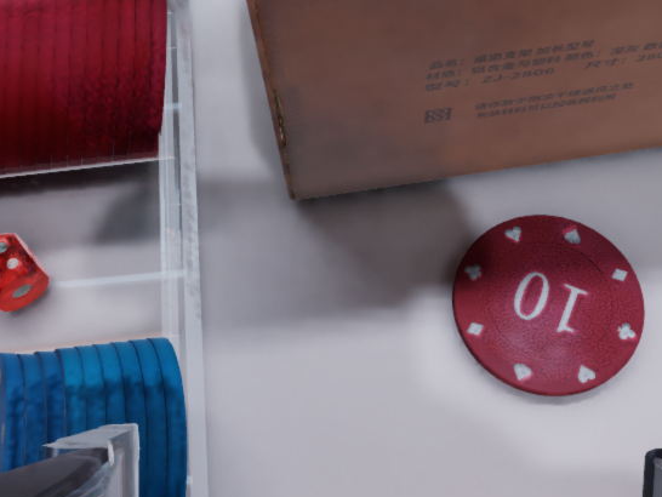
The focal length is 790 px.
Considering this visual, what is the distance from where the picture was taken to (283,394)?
161 millimetres

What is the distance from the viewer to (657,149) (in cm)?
17.9

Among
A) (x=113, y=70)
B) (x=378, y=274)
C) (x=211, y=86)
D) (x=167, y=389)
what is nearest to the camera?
(x=167, y=389)

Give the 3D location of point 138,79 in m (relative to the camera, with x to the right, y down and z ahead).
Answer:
(-0.037, -0.032, 0.151)

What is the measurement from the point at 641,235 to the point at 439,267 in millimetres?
45

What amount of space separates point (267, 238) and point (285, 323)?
2.0 cm

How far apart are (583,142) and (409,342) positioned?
5.8 cm

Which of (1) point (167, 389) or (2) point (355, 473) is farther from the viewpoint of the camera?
(2) point (355, 473)

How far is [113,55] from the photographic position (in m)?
0.150

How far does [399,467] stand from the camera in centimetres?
15.5

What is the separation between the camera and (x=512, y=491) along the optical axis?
152mm

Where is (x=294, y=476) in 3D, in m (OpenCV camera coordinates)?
(-0.007, 0.045, 0.155)

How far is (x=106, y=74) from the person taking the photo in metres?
0.150

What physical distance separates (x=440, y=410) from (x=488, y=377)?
1.2 centimetres

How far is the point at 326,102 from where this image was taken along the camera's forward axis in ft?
0.473

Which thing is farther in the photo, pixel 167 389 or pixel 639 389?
pixel 639 389

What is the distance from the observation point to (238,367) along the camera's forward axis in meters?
0.164
